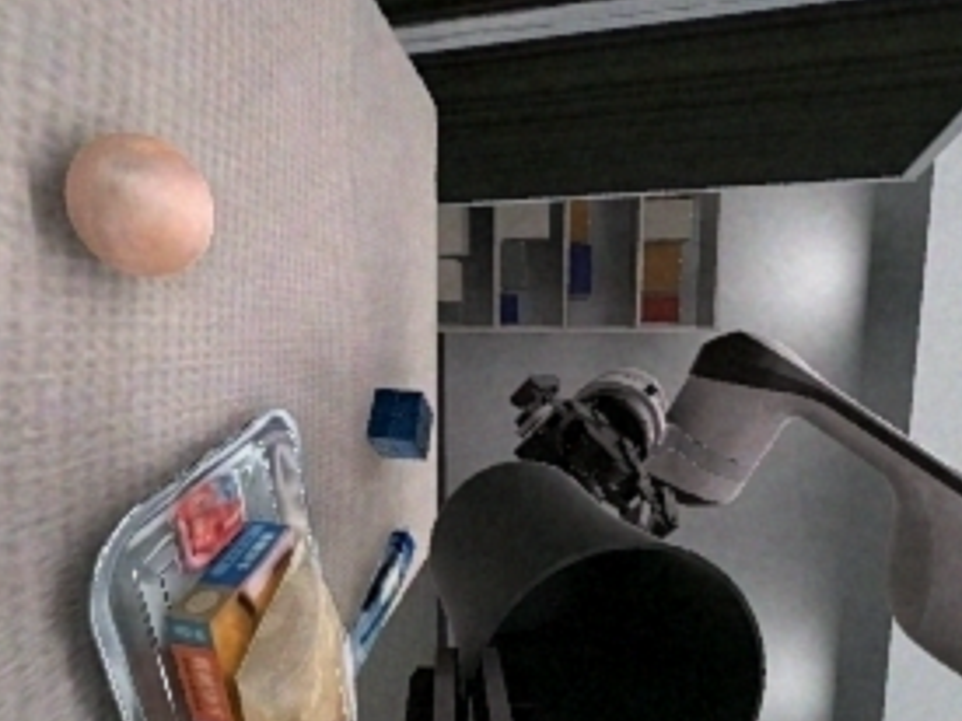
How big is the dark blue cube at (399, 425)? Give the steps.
True span ~ 7.7 cm
Opposite edges: (397, 458), (403, 389)
Span in the image = sqrt((403 - 397)**2 + (458 - 389)**2) = 69 px
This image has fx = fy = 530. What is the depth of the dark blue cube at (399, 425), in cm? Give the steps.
Distance from the camera = focal length * true span / span in the image = 530 * 7.7 / 69 = 59.1 cm
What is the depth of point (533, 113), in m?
1.181
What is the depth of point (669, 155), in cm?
126.8
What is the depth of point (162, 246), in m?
0.225
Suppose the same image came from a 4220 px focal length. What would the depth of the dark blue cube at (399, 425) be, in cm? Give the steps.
Distance from the camera = focal length * true span / span in the image = 4220 * 7.7 / 69 = 470.9 cm
